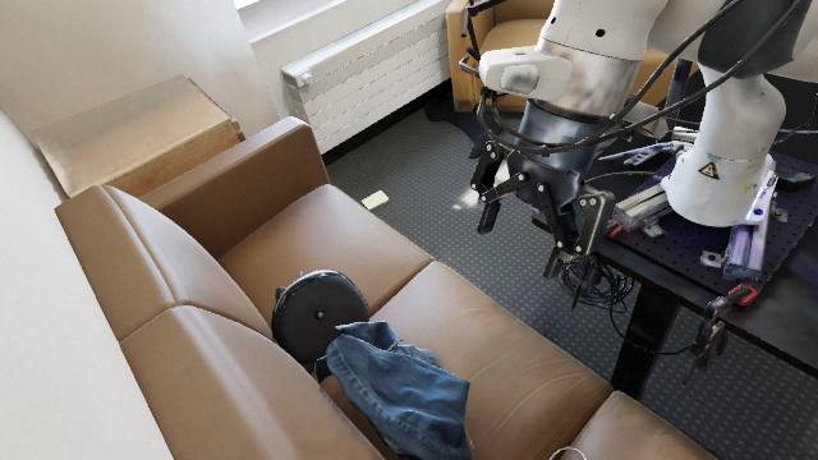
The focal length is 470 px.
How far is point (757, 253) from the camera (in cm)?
84.3
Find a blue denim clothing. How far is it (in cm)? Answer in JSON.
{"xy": [390, 372], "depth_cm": 95.9}
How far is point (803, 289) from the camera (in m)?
0.841
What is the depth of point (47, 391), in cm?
45.0
